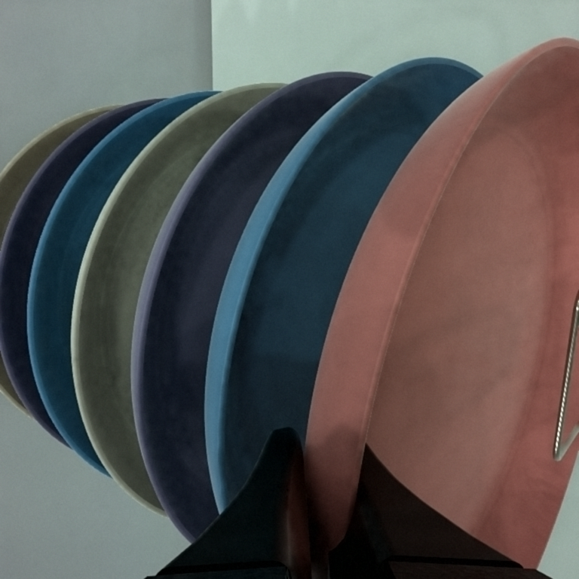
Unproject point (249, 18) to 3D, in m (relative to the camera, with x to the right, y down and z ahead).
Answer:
(-0.028, -0.187, 0.338)

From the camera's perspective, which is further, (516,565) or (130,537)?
(130,537)

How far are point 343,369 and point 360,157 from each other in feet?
0.333

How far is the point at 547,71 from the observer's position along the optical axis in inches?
5.42

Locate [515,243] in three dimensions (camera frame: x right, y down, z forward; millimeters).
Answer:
(83, -17, 180)

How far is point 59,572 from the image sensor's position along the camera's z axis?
396mm

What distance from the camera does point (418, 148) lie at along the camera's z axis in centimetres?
10.0

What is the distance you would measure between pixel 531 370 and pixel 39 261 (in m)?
0.213

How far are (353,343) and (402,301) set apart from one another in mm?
45

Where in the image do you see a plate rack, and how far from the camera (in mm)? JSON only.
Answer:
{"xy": [559, 430], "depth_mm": 158}

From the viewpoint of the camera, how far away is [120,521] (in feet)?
1.421

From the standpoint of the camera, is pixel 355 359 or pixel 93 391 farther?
pixel 93 391

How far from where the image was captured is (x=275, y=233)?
145mm

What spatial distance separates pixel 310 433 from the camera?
95 mm

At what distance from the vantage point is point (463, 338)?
0.523 ft

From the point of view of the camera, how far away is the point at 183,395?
0.174 meters

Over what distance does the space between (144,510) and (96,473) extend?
0.246 feet

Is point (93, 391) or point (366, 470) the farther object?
point (93, 391)
